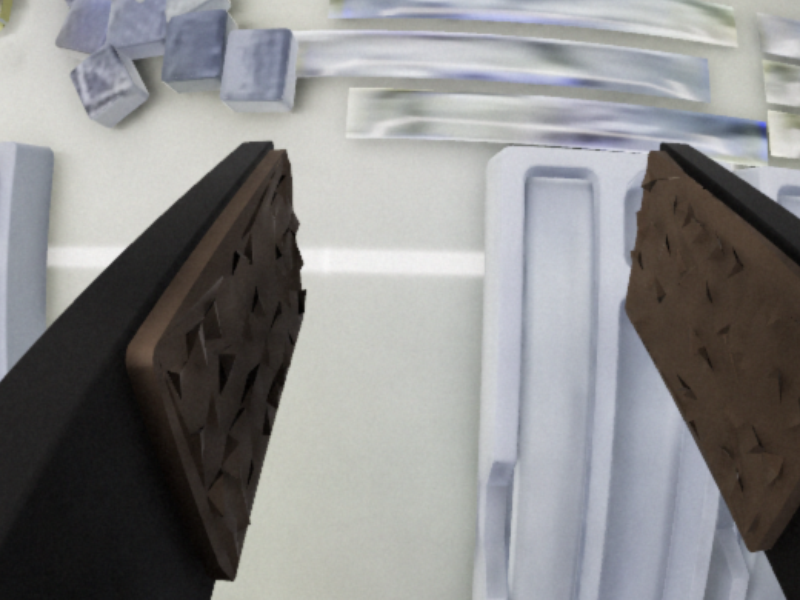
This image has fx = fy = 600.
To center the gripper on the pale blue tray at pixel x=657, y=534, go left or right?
Right.
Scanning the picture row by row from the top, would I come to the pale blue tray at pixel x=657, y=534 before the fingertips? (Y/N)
N.
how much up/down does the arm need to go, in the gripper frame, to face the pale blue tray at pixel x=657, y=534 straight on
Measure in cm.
Down by 17.4 cm.
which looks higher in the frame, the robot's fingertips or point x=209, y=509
The robot's fingertips.
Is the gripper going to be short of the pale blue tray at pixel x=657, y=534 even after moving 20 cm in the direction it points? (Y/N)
N.
